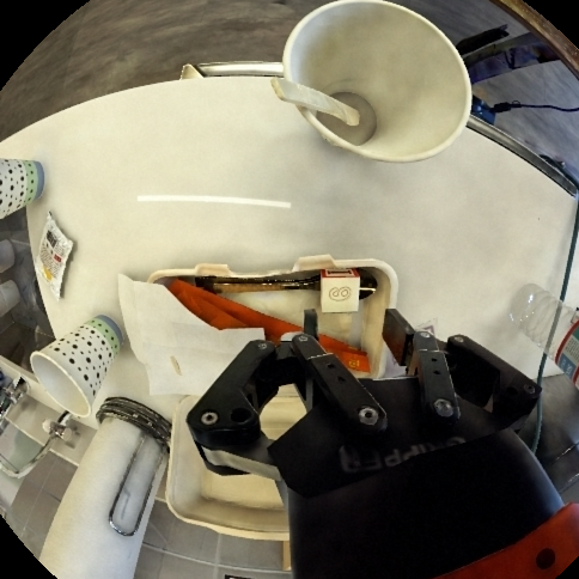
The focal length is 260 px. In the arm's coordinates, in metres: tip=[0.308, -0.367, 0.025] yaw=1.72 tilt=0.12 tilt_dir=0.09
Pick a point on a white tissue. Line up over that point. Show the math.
White tissue: at (201, 365)
Where the gripper would land: (340, 298)
Gap right in the image ~ -0.139 m
Gap up in the image ~ -0.090 m
Image right, in the arm's axes = (cos(yaw), sin(yaw)) = (cos(1.72), sin(1.72)) = (-0.149, 0.989)
Image up, in the arm's axes = (-sin(yaw), cos(yaw)) = (-0.989, -0.149)
Move = gap right * image right + gap up * image up = -0.139 * (-0.149, 0.989) + (-0.090) * (-0.989, -0.149) = (0.110, -0.124) m
New position = tip + move = (0.308, -0.367) + (0.110, -0.124) = (0.418, -0.491) m
Distance to move = sqrt(0.110**2 + (-0.124)**2) = 0.166 m
Already lined up (within 0.02 m)? 0.166 >= 0.02, so no
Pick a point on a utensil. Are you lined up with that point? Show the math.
Utensil: at (253, 286)
Where the gripper would land: (340, 298)
Gap right in the image ~ -0.076 m
Gap up in the image ~ -0.005 m (as if seen from straight overhead; perspective puts the point's pixel above the landing spot)
Image right, in the arm's axes = (cos(yaw), sin(yaw)) = (cos(1.72), sin(1.72)) = (-0.149, 0.989)
Image up, in the arm's axes = (-sin(yaw), cos(yaw)) = (-0.989, -0.149)
Move = gap right * image right + gap up * image up = -0.076 * (-0.149, 0.989) + (-0.005) * (-0.989, -0.149) = (0.016, -0.074) m
New position = tip + move = (0.308, -0.367) + (0.016, -0.074) = (0.324, -0.441) m
Distance to move = sqrt(0.016**2 + (-0.074)**2) = 0.076 m
Lined up (within 0.02 m)? 0.076 >= 0.02, so no
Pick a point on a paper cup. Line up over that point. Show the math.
Paper cup: at (81, 348)
Where the gripper would land: (340, 298)
Gap right in the image ~ -0.259 m
Gap up in the image ~ -0.044 m
Image right, in the arm's axes = (cos(yaw), sin(yaw)) = (cos(1.72), sin(1.72)) = (-0.149, 0.989)
Image up, in the arm's axes = (-sin(yaw), cos(yaw)) = (-0.989, -0.149)
Move = gap right * image right + gap up * image up = -0.259 * (-0.149, 0.989) + (-0.044) * (-0.989, -0.149) = (0.082, -0.250) m
New position = tip + move = (0.308, -0.367) + (0.082, -0.250) = (0.390, -0.617) m
Distance to move = sqrt(0.082**2 + (-0.250)**2) = 0.263 m
Already lined up (within 0.02 m)? 0.263 >= 0.02, so no
